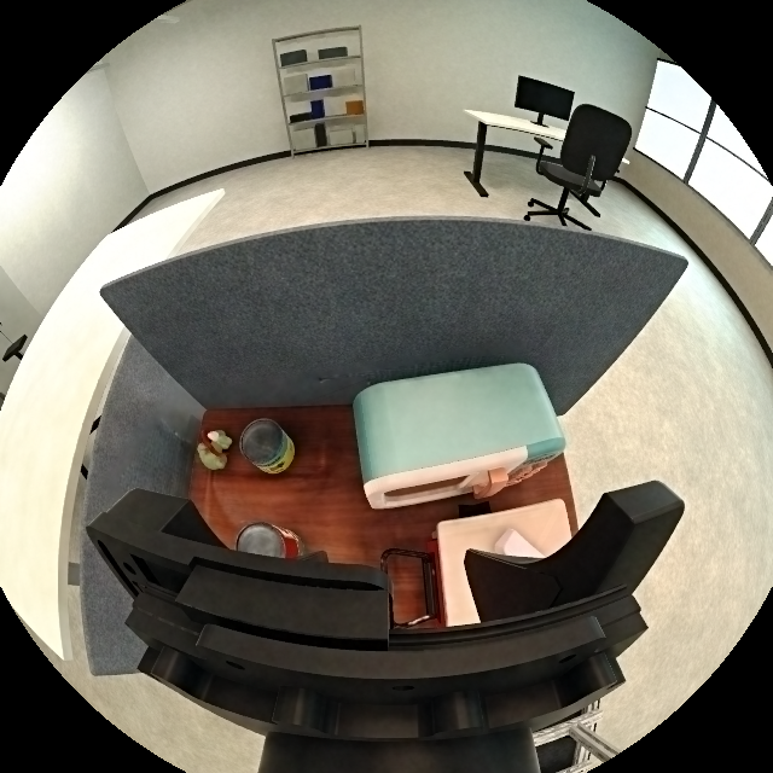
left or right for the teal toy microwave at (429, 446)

right

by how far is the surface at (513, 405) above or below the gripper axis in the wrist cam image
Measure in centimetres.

up 3

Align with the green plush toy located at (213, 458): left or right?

left

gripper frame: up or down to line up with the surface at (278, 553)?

down

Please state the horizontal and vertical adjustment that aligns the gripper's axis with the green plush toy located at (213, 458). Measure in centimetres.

left 27, down 9

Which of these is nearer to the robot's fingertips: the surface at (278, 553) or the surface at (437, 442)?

surface at (437, 442)

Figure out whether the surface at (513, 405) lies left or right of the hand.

right

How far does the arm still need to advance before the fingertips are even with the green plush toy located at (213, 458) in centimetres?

22

